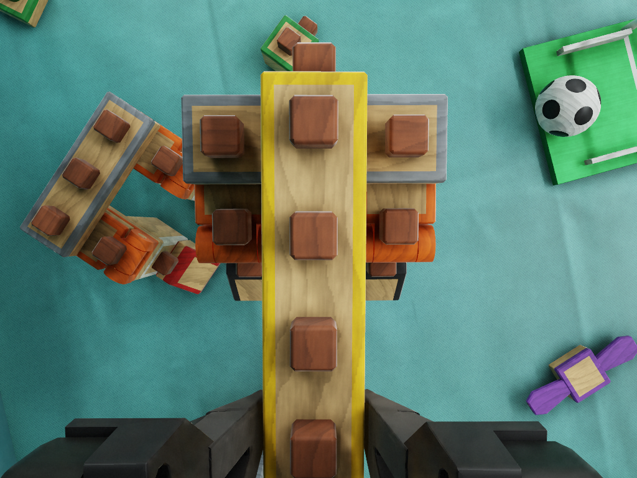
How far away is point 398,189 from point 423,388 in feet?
0.84

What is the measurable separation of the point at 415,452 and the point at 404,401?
313 mm

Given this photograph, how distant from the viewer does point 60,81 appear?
1.305 feet

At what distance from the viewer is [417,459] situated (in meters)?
0.11

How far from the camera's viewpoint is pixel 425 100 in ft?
0.58

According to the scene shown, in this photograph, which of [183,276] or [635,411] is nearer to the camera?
[183,276]

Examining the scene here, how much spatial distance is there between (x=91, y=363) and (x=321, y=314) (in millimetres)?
322

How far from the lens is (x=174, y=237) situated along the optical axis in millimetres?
371

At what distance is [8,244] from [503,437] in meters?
0.42

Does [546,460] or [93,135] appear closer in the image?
[546,460]

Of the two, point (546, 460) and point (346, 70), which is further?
point (346, 70)

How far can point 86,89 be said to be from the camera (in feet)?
1.31

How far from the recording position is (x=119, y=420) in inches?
3.99

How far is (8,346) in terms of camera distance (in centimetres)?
40.3

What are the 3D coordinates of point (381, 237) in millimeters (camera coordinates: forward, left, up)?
(192, -24, 1)

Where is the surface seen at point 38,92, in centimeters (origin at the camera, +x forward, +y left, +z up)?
(39.8, 22.4, 11.7)

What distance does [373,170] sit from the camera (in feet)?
0.59
